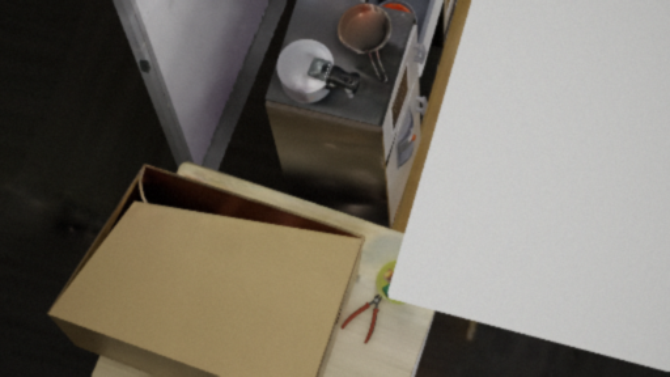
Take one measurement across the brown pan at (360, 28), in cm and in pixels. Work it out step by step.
Real span ≈ 11.2 cm
Opposite edges: (358, 53), (391, 21)
Span in pixels = √((391 − 358)² + (53 − 21)²) = 46 px
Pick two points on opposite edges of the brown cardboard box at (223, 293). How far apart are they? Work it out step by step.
Real span ≈ 66.0 cm
Opposite edges: (88, 248), (338, 331)
Span in pixels = √((338 − 88)² + (331 − 248)²) = 263 px
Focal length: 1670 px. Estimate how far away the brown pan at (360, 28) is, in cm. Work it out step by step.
Distance = focal length × real span ÷ span in pixels = 1670 × 11.2 ÷ 46 = 406.6 cm
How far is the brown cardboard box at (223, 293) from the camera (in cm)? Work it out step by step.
Distance = focal length × real span ÷ span in pixels = 1670 × 66.0 ÷ 263 = 419.1 cm
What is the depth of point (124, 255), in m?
4.08
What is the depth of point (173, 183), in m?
4.14
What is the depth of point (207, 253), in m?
4.07
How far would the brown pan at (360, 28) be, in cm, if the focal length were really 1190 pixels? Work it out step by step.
Distance = focal length × real span ÷ span in pixels = 1190 × 11.2 ÷ 46 = 289.7 cm
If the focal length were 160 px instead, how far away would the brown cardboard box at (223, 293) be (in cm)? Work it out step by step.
Distance = focal length × real span ÷ span in pixels = 160 × 66.0 ÷ 263 = 40.2 cm
